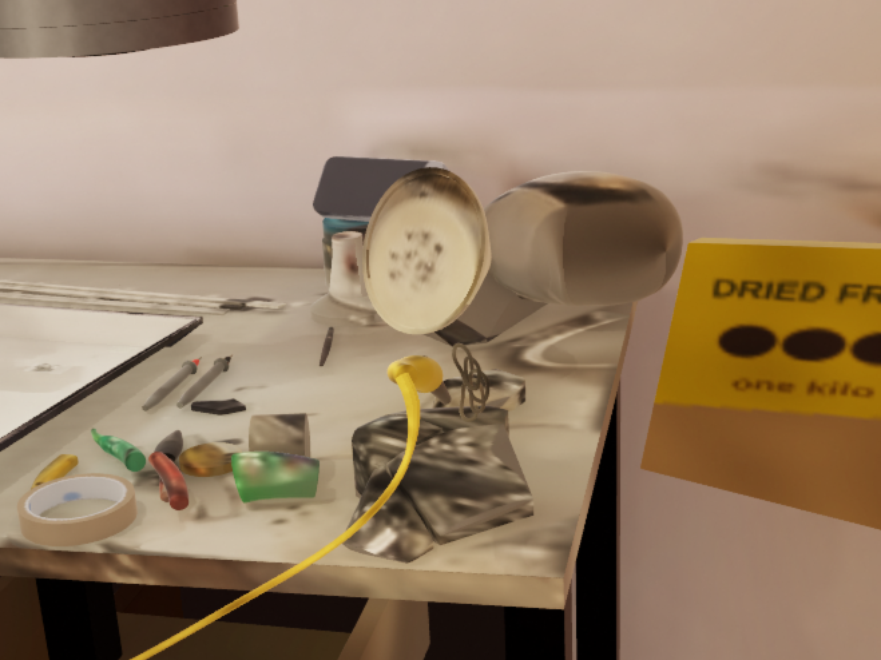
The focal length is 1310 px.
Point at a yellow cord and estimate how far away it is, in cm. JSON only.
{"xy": [407, 393], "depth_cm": 81.3}
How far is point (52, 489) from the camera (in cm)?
102.4
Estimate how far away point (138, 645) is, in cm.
124.4
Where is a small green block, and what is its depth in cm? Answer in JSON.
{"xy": [250, 476], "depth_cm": 99.0}
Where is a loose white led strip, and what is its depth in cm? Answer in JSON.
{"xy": [48, 286], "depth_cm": 161.8}
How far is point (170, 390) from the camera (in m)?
1.244
